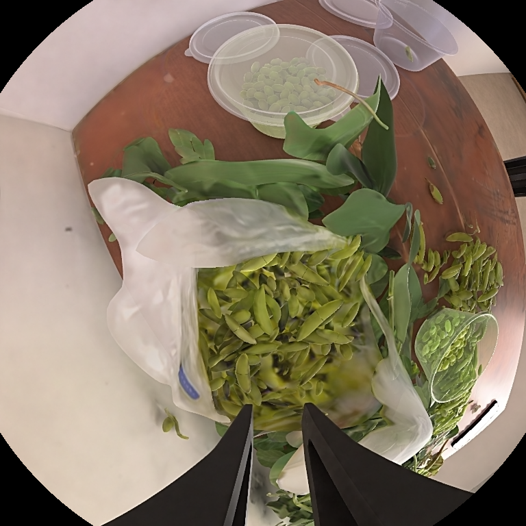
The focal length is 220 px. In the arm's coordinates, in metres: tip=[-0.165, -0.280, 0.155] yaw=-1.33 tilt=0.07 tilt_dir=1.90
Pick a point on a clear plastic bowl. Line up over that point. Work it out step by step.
Clear plastic bowl: pixel (445, 331)
Where the gripper would land: (278, 319)
Error right in the image ≈ 0.174 m
Error up in the image ≈ -0.023 m
Image right, in the arm's axes = (cos(yaw), sin(yaw)) = (cos(-1.33), sin(-1.33)) = (0.238, -0.971)
Image up, in the arm's axes = (-sin(yaw), cos(yaw)) = (0.971, 0.238)
Move = error right × image right + error up × image up = 0.174 × (0.238, -0.971) + (-0.023) × (0.971, 0.238) = (0.019, -0.174) m
Goal = tip + move = (-0.165, -0.280) + (0.019, -0.174) = (-0.146, -0.454) m
Length of the move = √(0.019² + (-0.174)²) = 0.175 m
Lined up to begin with (within 0.02 m)? 0.175 ≥ 0.02, so no
